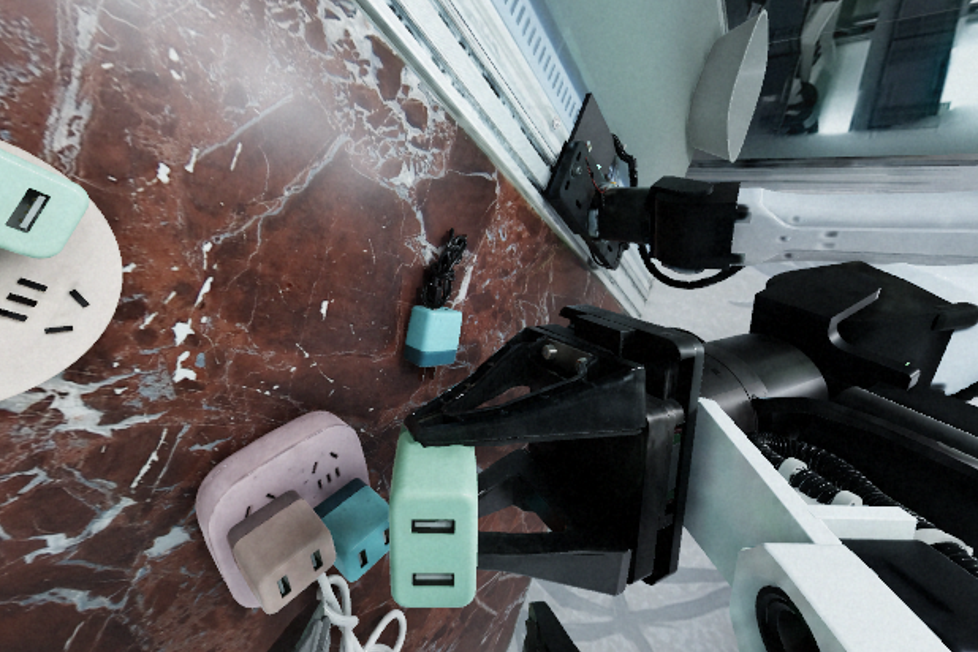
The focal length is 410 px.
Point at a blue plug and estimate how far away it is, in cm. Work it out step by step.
Position in the image: (435, 339)
Opposite edges: (406, 339), (457, 348)
Apparent size = √((457 − 406)² + (348 − 339)²) = 52 px
True size ≈ 4.3 cm
Depth = focal length × true size / apparent size = 410 × 4.3 / 52 = 33.9 cm
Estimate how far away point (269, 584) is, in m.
0.196
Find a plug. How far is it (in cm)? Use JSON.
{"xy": [272, 573], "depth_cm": 19.7}
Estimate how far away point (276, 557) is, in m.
0.204
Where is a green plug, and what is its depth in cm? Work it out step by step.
Position in the image: (448, 567)
Opposite edges: (389, 515), (477, 515)
Apparent size = 477 − 389 = 88 px
True size ≈ 2.5 cm
Depth = focal length × true size / apparent size = 410 × 2.5 / 88 = 11.6 cm
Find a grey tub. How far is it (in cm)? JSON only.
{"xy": [739, 62], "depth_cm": 65.0}
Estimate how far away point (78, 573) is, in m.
0.204
